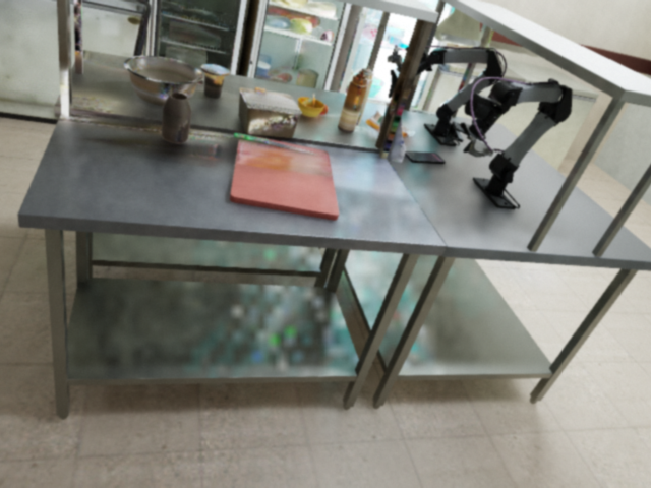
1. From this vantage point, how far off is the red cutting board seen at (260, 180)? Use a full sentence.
In camera coordinates, the red cutting board seen at (260, 180) has a depth of 1.59 metres.
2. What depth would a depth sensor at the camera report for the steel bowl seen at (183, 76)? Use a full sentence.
Looking through the camera, the steel bowl seen at (183, 76) is about 2.00 metres away.
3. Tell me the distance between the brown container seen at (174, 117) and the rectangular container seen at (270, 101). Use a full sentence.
The segment joining the brown container seen at (174, 117) and the rectangular container seen at (270, 101) has a length of 0.40 metres.
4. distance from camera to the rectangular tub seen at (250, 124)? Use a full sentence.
The rectangular tub seen at (250, 124) sits 1.84 metres from the camera.
